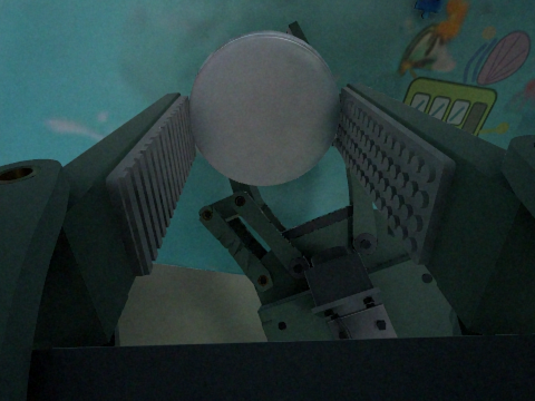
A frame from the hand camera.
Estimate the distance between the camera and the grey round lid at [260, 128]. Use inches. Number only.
4.4
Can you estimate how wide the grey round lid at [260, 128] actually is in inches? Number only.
2.0
